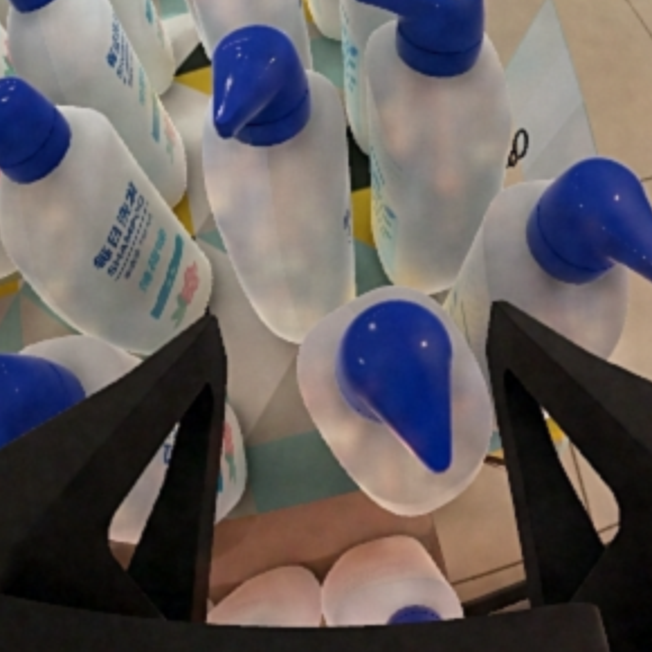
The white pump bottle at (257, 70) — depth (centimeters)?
Roughly 16.6 centimeters.
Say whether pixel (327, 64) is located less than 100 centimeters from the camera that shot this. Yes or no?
yes
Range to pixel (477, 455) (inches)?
Estimated at 7.9 inches.
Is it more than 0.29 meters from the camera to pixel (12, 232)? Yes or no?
no
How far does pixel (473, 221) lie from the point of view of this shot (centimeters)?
Around 26.1 centimeters.
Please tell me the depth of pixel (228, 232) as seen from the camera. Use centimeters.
22.9 centimeters or so.
